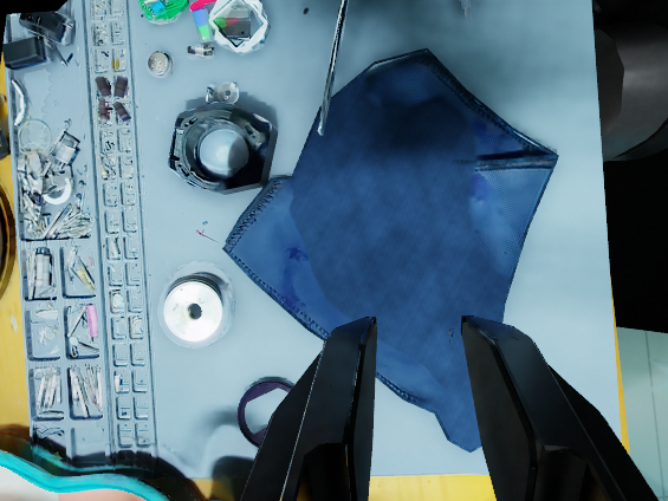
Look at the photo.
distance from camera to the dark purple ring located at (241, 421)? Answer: 7.6 inches.
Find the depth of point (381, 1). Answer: 7.3 inches.
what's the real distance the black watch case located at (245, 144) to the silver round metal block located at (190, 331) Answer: 3.6 inches.
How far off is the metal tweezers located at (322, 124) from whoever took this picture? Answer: 5.5 inches.
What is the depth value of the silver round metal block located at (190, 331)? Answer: 7.5 inches.
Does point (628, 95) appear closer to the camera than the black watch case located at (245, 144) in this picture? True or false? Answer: False.
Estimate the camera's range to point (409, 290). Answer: 7.1 inches.
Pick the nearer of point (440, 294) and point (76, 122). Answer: Point (440, 294).
